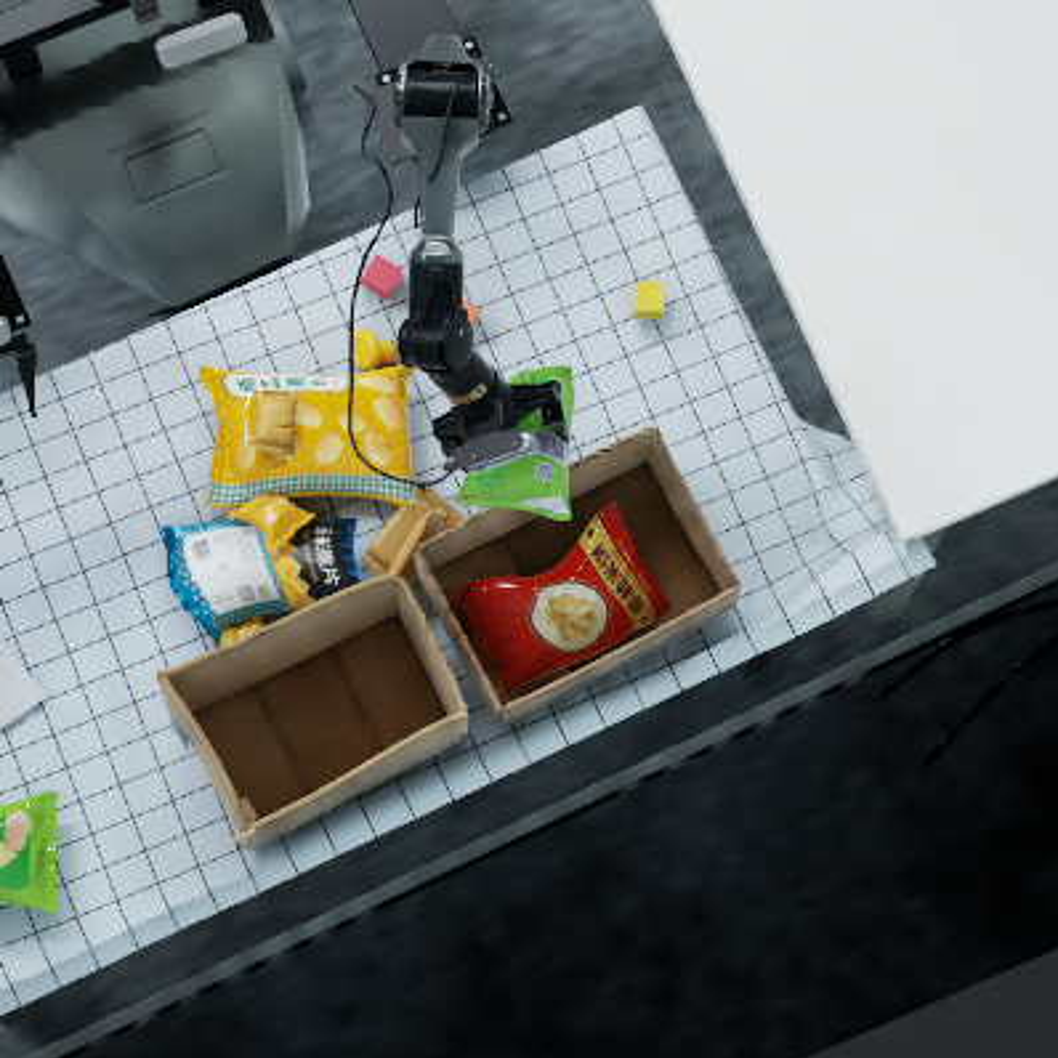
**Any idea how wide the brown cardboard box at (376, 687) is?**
Around 0.29 metres across.

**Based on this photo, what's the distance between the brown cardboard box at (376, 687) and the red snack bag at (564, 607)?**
The distance is about 0.24 metres.

